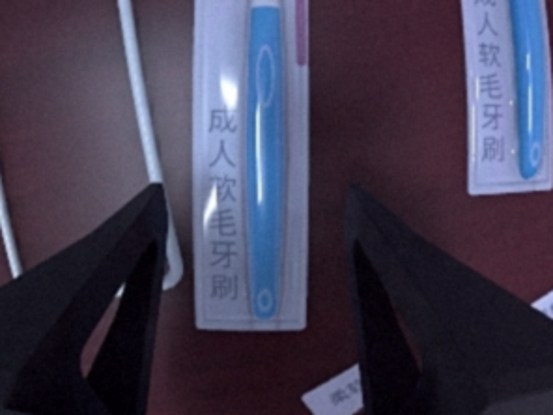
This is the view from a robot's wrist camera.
What's the camera's distance to the spot at (471,298), in cm? Return JSON.
=> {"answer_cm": 6.5}
How far is the spot at (70,189) from where the picture was taken, in cm? Return JSON.
=> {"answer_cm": 15.9}
How far off is the spot at (316,268) from the spot at (471,298), in cm? Return JSON.
=> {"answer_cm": 10.2}
What depth does the camera see the spot at (184,257) at, in cm? Return JSON.
=> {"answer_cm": 16.4}
What's the camera's distance to the spot at (312,17), in cm? Return JSON.
=> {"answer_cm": 15.2}
Please determine how far apart the spot at (172,223) and the spot at (312,17) are. [cm] Return JSON.
=> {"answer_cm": 8.8}
